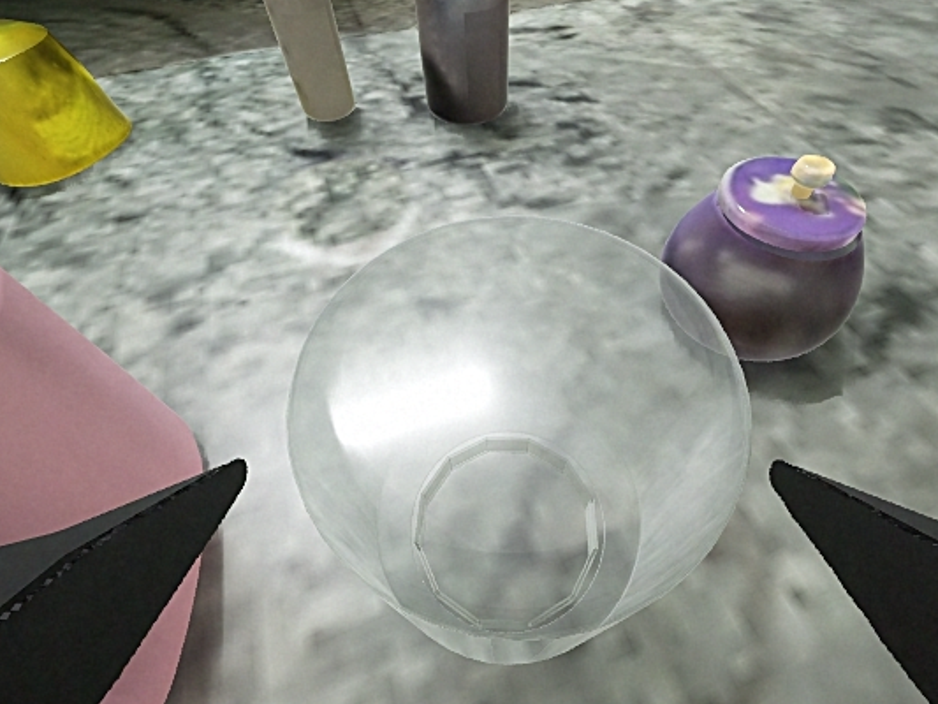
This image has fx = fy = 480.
> Determine whether the dark bottle seen at (x=456, y=50) or the yellow container seen at (x=27, y=129) is closer to the gripper's fingertip.
The dark bottle
> does the gripper need to shift right to line up with the red capped bottle seen at (x=331, y=90)
No
> State the up/down offset of the spot at (x=826, y=308) from the gripper's pointing line in the end effector's frame.
Up by 0.4 cm
